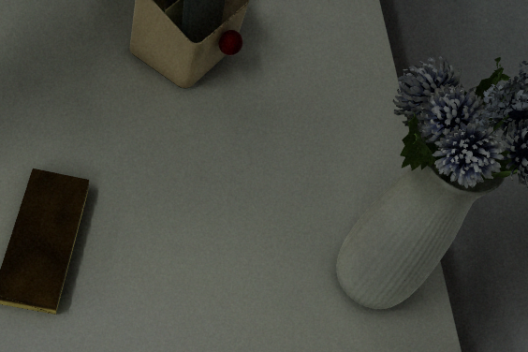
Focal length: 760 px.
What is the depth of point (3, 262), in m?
0.77
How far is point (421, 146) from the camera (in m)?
0.61
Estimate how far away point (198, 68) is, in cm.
95.4
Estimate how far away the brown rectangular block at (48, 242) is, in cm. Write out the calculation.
Real size ≈ 6.4 cm
Edges: (12, 233), (72, 249)
Size in pixels = √((72 − 12)² + (249 − 233)²) = 62 px
Distance from the camera = focal length × real size / size in pixels = 760 × 6.4 / 62 = 78.5 cm
